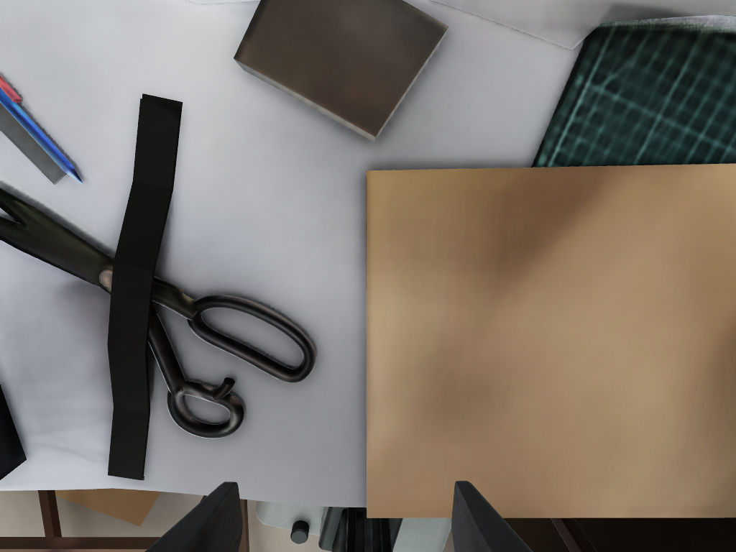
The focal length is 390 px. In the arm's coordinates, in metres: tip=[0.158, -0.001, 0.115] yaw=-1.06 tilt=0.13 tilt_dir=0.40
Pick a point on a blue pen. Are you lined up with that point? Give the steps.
Blue pen: pixel (10, 103)
Where the gripper would land: (357, 300)
Gap right in the picture ≈ -0.206 m
Gap up in the picture ≈ 0.123 m
Picture right, in the arm's axes = (cos(yaw), sin(yaw)) = (cos(-1.06), sin(-1.06)) = (0.489, -0.872)
Picture up, in the arm's axes = (-sin(yaw), cos(yaw)) = (0.872, 0.489)
Move = gap right · picture right + gap up · picture up = -0.206 · (0.489, -0.872) + 0.123 · (0.872, 0.489) = (0.007, 0.240) m
Target = tip + move = (0.158, -0.001) + (0.007, 0.240) = (0.165, 0.239) m
Distance to move = √(0.007² + 0.240²) = 0.240 m
Lined up (within 0.02 m)? 0.240 ≥ 0.02, so no
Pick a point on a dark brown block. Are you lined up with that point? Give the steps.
Dark brown block: pixel (367, 85)
Where the gripper would land: (357, 300)
Gap right in the picture ≈ 0.006 m
Gap up in the picture ≈ 0.130 m
Picture right, in the arm's axes = (cos(yaw), sin(yaw)) = (cos(-1.06), sin(-1.06)) = (0.489, -0.872)
Picture up, in the arm's axes = (-sin(yaw), cos(yaw)) = (0.872, 0.489)
Move = gap right · picture right + gap up · picture up = 0.006 · (0.489, -0.872) + 0.130 · (0.872, 0.489) = (0.116, 0.058) m
Target = tip + move = (0.158, -0.001) + (0.116, 0.058) = (0.274, 0.057) m
Distance to move = √(0.116² + 0.058²) = 0.130 m
Lined up (within 0.02 m)? 0.130 ≥ 0.02, so no
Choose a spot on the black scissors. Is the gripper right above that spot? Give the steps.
Black scissors: pixel (192, 307)
Where the gripper would land: (357, 300)
Gap right in the picture ≈ -0.107 m
Gap up in the picture ≈ -0.002 m
Picture right, in the arm's axes = (cos(yaw), sin(yaw)) = (cos(-1.06), sin(-1.06)) = (0.489, -0.872)
Picture up, in the arm's axes = (-sin(yaw), cos(yaw)) = (0.872, 0.489)
Move = gap right · picture right + gap up · picture up = -0.107 · (0.489, -0.872) + (-0.002) · (0.872, 0.489) = (-0.054, 0.092) m
Target = tip + move = (0.158, -0.001) + (-0.054, 0.092) = (0.104, 0.091) m
Distance to move = √((-0.054)² + 0.092²) = 0.107 m
Lined up (within 0.02 m)? 0.107 ≥ 0.02, so no
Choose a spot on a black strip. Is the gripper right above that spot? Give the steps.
Black strip: pixel (152, 162)
Where the gripper would land: (357, 300)
Gap right in the picture ≈ -0.128 m
Gap up in the picture ≈ 0.089 m
Picture right, in the arm's axes = (cos(yaw), sin(yaw)) = (cos(-1.06), sin(-1.06)) = (0.489, -0.872)
Picture up, in the arm's axes = (-sin(yaw), cos(yaw)) = (0.872, 0.489)
Move = gap right · picture right + gap up · picture up = -0.128 · (0.489, -0.872) + 0.089 · (0.872, 0.489) = (0.015, 0.155) m
Target = tip + move = (0.158, -0.001) + (0.015, 0.155) = (0.173, 0.154) m
Distance to move = √(0.015² + 0.155²) = 0.156 m
Lined up (within 0.02 m)? 0.156 ≥ 0.02, so no
